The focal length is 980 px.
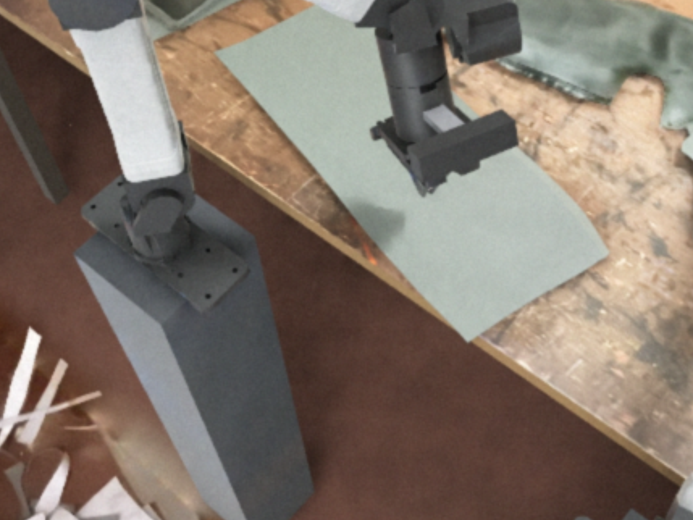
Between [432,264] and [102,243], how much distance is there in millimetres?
355

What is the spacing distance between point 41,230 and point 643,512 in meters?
1.314

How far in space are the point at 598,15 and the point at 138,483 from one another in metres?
1.126

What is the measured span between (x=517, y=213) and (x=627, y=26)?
30.2 centimetres

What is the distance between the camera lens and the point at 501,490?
1.715 meters

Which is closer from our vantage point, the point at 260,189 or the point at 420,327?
the point at 260,189

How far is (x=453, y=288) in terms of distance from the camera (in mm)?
996

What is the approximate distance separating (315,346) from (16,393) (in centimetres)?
58.2

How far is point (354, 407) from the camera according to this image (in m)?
1.812

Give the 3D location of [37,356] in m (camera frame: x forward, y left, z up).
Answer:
(1.904, 0.607, -0.189)

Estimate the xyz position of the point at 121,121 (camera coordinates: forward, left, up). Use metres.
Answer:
(0.846, 0.195, 0.120)

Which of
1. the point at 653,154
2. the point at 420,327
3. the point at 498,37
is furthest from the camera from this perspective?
the point at 420,327

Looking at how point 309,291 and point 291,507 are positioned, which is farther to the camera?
point 309,291

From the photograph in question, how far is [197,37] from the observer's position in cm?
121.0

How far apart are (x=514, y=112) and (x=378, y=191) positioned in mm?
190

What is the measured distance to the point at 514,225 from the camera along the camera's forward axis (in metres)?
1.031

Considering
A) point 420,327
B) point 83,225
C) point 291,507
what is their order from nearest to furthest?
1. point 291,507
2. point 420,327
3. point 83,225

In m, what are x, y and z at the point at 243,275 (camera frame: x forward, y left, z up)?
(1.007, 0.107, -0.016)

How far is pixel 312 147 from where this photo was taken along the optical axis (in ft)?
3.590

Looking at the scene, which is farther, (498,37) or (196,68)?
(196,68)

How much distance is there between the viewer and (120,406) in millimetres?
1837

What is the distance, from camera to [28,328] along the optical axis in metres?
1.939

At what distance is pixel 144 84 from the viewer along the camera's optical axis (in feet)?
2.672
